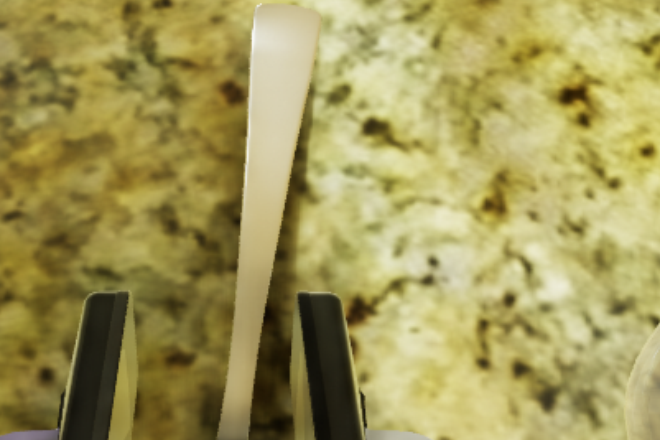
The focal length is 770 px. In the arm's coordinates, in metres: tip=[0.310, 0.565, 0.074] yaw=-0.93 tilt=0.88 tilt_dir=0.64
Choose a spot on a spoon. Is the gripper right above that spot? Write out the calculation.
Spoon: at (277, 37)
Going straight down, the gripper lands at: (215, 345)
Error right in the picture ≈ 0.014 m
Error up in the picture ≈ 0.068 m
Picture right, in the arm's axes = (cos(yaw), sin(yaw)) = (cos(-0.93), sin(-0.93)) = (0.598, -0.802)
Picture up, in the arm's axes = (-sin(yaw), cos(yaw)) = (0.802, 0.598)
Move = error right * picture right + error up * picture up = 0.014 * (0.598, -0.802) + 0.068 * (0.802, 0.598) = (0.063, 0.029) m
Target = tip + move = (0.310, 0.565) + (0.063, 0.029) = (0.373, 0.594) m
Length of the move = sqrt(0.063^2 + 0.029^2) = 0.069 m
Lined up (within 0.02 m)? 0.069 >= 0.02, so no
